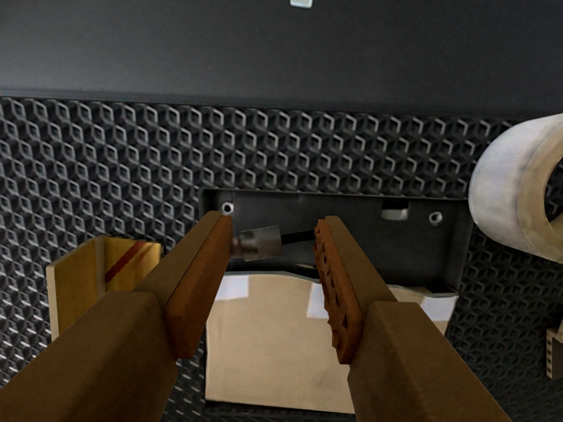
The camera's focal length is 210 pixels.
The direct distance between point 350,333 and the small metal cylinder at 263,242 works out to 0.034 m.
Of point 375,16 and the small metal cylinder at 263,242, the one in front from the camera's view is the small metal cylinder at 263,242.
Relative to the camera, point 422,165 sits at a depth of 0.086 m.
